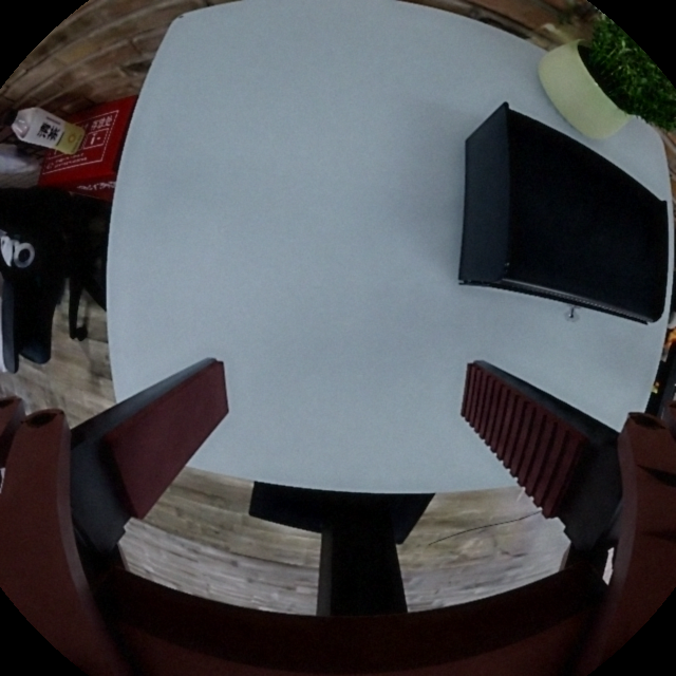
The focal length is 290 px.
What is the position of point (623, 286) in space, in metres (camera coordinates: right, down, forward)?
(0.270, -0.048, 0.175)

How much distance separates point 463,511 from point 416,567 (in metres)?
0.542

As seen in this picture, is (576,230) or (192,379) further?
(576,230)

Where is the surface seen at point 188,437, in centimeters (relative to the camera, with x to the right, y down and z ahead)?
(-3.9, 2.6, 6.5)

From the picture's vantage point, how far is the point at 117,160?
422mm

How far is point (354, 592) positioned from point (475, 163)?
24.23 inches

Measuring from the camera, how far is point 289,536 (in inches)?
49.78

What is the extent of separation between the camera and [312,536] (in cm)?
126.1

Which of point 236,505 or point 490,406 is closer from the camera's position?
point 490,406

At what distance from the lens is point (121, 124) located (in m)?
0.391

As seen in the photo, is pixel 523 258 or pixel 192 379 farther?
pixel 523 258

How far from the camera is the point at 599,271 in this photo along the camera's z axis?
0.568 feet

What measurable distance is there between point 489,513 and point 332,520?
123.0 cm

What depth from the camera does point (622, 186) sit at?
154 millimetres

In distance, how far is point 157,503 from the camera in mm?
1250

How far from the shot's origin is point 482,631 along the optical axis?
0.011 meters

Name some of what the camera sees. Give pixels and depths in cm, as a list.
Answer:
- tall drink bottle [77,141]: 37.1 cm
- artificial plant [579,118]: 17.6 cm
- black box [560,192]: 16.2 cm

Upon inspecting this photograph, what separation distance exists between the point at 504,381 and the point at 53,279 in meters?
1.052
